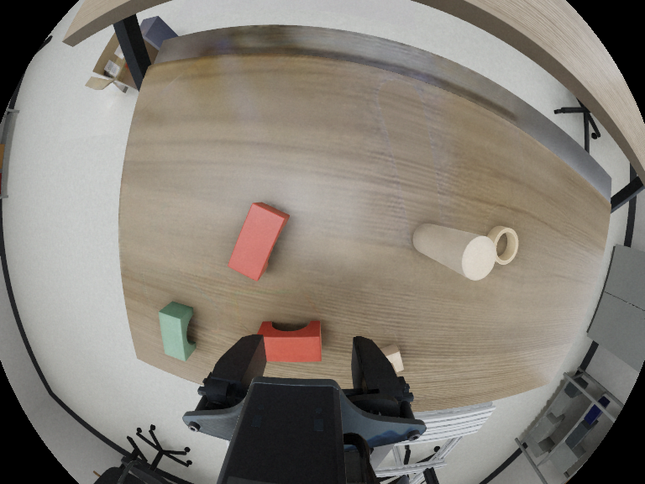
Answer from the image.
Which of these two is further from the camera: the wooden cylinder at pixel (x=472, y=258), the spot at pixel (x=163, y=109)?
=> the spot at pixel (x=163, y=109)
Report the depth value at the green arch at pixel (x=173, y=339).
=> 20.8 cm
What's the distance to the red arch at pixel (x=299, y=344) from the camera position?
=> 20.5 cm
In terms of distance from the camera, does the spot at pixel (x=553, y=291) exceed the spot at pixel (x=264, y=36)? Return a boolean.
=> true
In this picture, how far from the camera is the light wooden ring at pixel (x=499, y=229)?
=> 20.4 cm
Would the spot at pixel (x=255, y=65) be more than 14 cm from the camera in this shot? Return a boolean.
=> true
